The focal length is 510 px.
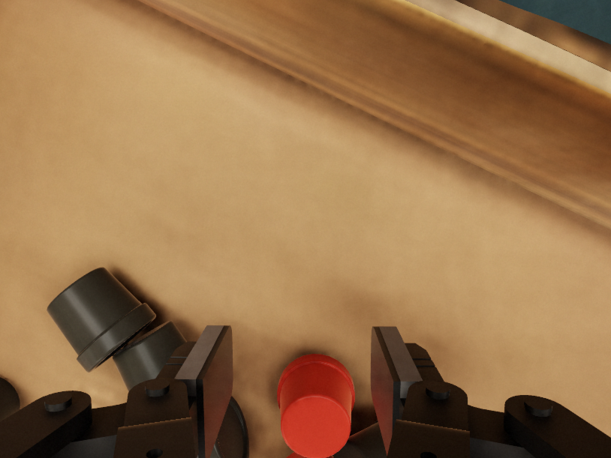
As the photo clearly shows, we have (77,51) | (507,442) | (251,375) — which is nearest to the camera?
(507,442)

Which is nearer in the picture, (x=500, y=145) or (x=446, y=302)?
(x=500, y=145)

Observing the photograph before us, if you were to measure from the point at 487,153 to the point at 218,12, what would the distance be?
0.090 metres

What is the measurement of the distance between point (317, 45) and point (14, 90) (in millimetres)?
130

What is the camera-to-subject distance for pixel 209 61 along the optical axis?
0.184 metres

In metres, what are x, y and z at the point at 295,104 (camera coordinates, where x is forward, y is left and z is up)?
(0.186, 0.004, 0.046)

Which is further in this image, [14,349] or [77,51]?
[14,349]

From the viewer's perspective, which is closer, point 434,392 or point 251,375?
point 434,392

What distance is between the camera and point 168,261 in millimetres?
198

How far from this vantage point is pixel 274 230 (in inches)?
7.66

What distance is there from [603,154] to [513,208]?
0.285 feet

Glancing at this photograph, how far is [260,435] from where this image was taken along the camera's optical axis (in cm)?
21.0

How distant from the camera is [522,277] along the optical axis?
19.6 centimetres

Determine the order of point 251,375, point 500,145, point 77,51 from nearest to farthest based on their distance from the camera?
1. point 500,145
2. point 77,51
3. point 251,375

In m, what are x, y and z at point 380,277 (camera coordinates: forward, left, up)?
(0.197, -0.029, -0.019)

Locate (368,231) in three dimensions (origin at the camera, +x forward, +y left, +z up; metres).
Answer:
(0.194, -0.024, -0.001)

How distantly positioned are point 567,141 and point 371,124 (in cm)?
8.7

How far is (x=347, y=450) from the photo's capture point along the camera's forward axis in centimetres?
18.2

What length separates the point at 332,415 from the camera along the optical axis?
0.177 meters

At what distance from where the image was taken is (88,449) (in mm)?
100

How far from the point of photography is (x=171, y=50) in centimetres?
18.3

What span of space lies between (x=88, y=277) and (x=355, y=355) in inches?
4.10
